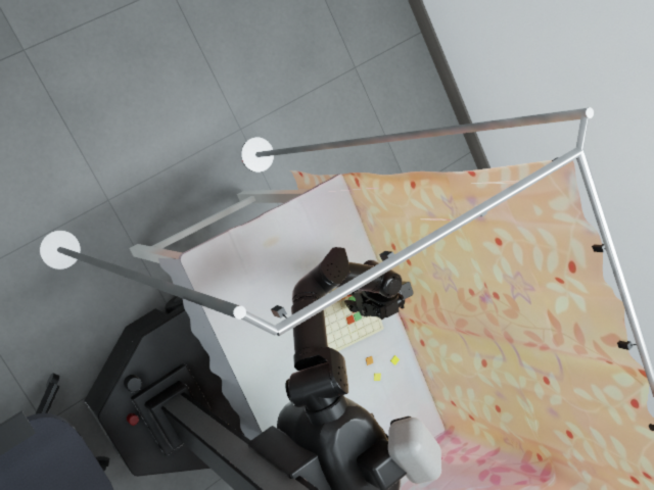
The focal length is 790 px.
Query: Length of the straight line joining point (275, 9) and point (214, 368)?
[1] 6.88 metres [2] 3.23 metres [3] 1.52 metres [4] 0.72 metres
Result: [3]
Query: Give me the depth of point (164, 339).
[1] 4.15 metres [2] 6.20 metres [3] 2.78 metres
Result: [3]
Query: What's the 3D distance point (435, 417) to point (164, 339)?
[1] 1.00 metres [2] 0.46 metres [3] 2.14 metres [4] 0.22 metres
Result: [1]
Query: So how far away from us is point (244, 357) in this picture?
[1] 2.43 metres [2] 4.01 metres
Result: [1]
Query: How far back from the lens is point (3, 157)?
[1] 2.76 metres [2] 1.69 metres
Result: [1]
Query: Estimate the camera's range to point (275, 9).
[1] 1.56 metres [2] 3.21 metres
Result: [2]
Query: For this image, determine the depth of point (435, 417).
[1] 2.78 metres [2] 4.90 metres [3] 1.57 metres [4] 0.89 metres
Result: [1]
